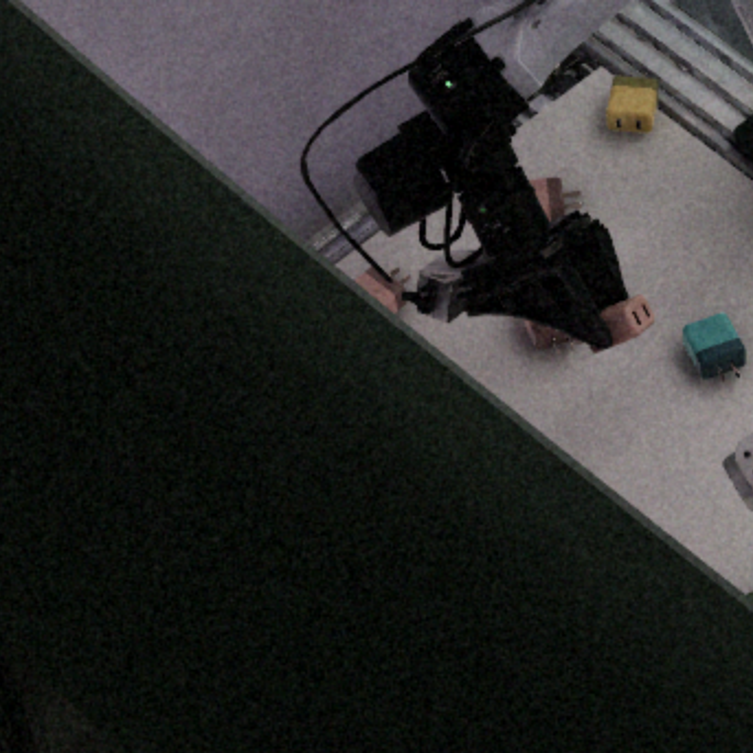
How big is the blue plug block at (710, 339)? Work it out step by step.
True size ~ 4.9 cm
Edge pixels: (701, 320), (727, 372)
Size in the image = sqrt((727 - 701)**2 + (372 - 320)**2) = 58 px
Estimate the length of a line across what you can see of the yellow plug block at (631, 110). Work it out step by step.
True size ~ 5.0 cm
Edge pixels: (628, 131), (636, 77)
Size in the image = sqrt((636 - 628)**2 + (131 - 77)**2) = 55 px
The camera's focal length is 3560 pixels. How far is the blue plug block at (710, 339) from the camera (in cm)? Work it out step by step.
Depth = focal length * true size / size in the image = 3560 * 4.9 / 58 = 300.8 cm
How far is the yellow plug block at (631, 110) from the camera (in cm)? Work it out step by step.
Depth = focal length * true size / size in the image = 3560 * 5.0 / 55 = 323.6 cm
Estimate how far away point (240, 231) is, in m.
1.996
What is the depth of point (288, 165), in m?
3.110
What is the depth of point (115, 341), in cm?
231.4
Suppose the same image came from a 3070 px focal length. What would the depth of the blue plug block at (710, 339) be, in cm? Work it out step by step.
Depth = focal length * true size / size in the image = 3070 * 4.9 / 58 = 259.4 cm
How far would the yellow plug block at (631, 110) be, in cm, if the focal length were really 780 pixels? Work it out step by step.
Depth = focal length * true size / size in the image = 780 * 5.0 / 55 = 70.9 cm
